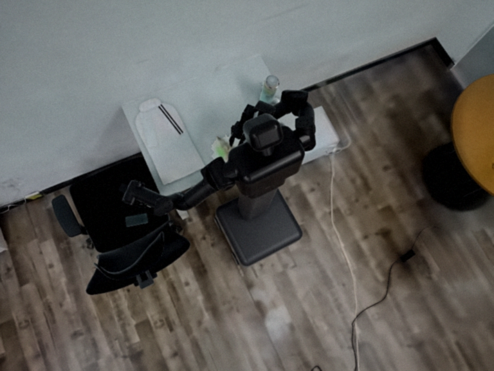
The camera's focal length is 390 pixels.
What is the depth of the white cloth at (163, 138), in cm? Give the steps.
Actual span ~ 24.4 cm
Opposite edges: (146, 147), (185, 128)
Span in pixels = sqrt((185 - 146)**2 + (147 - 128)**2) = 43 px
Distance from the camera = focal length * actual span / span in pixels = 390 * 24.4 / 43 = 221.3 cm
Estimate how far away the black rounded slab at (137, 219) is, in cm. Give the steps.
Actual span ~ 13.3 cm
Opposite edges: (125, 222), (147, 217)
Span in pixels = sqrt((147 - 125)**2 + (222 - 217)**2) = 23 px
Distance from the camera = focal length * actual span / span in pixels = 390 * 13.3 / 23 = 225.5 cm
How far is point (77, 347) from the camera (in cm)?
255.3
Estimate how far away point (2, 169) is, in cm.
233.0
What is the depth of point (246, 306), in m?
2.712
